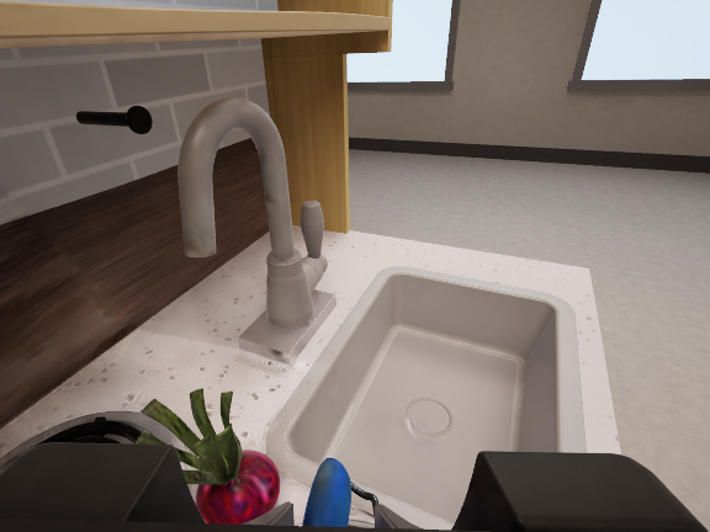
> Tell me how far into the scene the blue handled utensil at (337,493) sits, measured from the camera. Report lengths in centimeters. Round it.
16 cm
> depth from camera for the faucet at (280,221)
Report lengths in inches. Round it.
11 in
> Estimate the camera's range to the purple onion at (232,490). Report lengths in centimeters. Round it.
20 cm
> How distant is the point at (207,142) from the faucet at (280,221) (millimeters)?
94 mm
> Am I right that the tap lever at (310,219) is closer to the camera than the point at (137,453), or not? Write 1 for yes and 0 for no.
0
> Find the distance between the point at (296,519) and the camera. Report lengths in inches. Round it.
8 in
